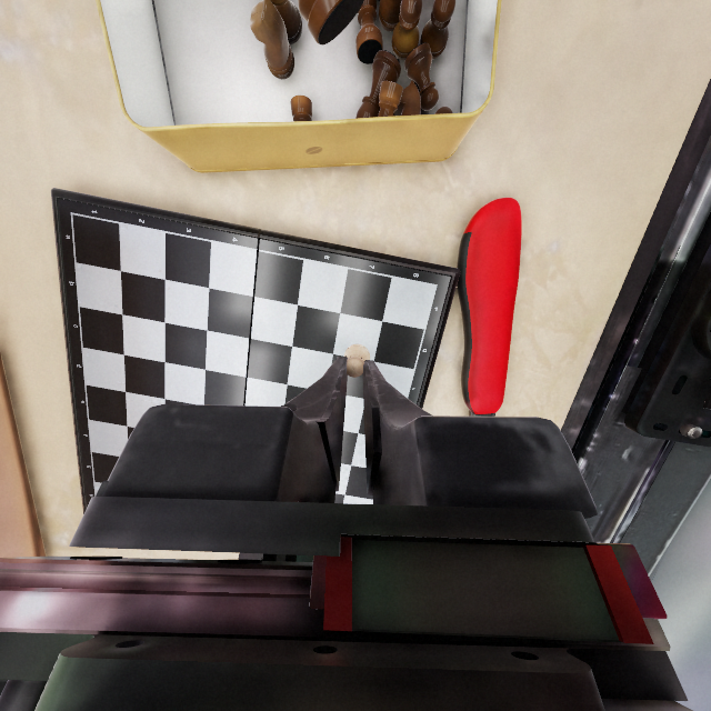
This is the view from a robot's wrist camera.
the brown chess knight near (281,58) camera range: 154 millimetres
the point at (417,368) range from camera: 205 millimetres
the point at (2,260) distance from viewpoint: 207 millimetres
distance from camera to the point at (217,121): 177 millimetres
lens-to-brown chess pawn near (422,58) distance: 154 millimetres
